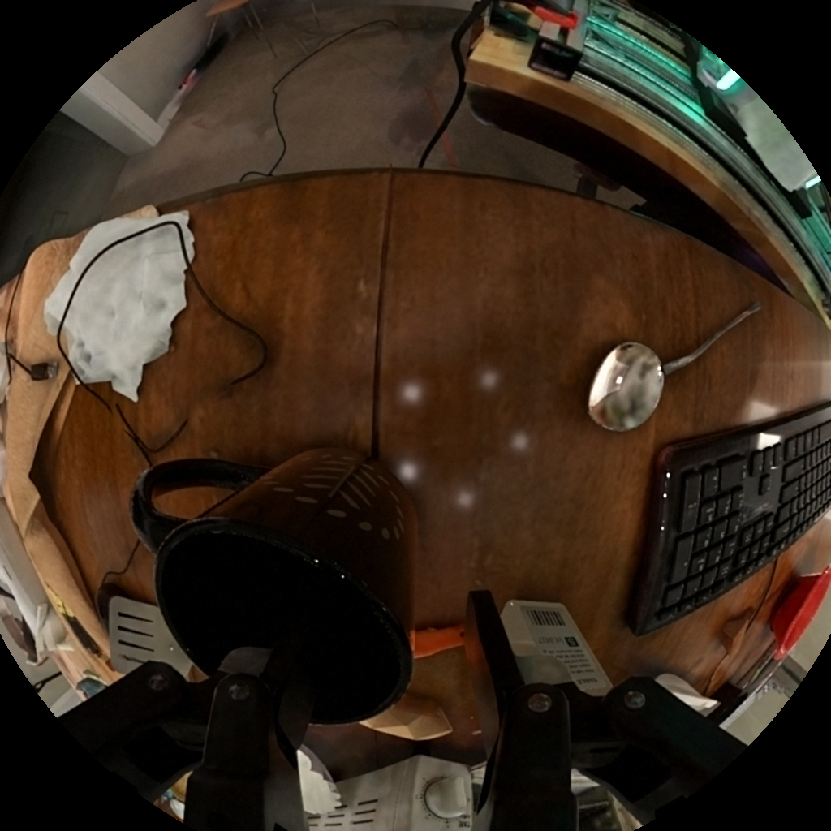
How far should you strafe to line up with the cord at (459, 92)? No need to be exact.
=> About 5 cm right, I think.
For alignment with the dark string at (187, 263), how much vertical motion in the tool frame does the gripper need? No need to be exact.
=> Should be 14 cm up.
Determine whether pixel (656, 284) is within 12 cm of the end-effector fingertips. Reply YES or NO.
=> NO
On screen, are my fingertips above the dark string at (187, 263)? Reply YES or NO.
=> NO.
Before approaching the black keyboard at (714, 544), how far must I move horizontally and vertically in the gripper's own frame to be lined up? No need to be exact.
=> To line the gripper up with the black keyboard at (714, 544) in its own frame, it should move 21 cm right and 4 cm down.
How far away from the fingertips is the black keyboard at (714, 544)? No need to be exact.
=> Something like 22 cm.
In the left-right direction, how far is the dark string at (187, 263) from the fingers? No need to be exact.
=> 12 cm left, approximately.
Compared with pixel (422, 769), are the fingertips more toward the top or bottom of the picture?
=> The fingertips are nearer the top of the picture than pixel (422, 769).
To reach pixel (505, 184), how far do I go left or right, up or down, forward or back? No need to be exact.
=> 6 cm right, 18 cm up and 8 cm forward, relative to the hand.
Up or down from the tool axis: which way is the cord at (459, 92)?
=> In the gripper's frame, the vertical direction toward the cord at (459, 92) is up.
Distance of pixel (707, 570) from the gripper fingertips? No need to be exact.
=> approx 23 cm
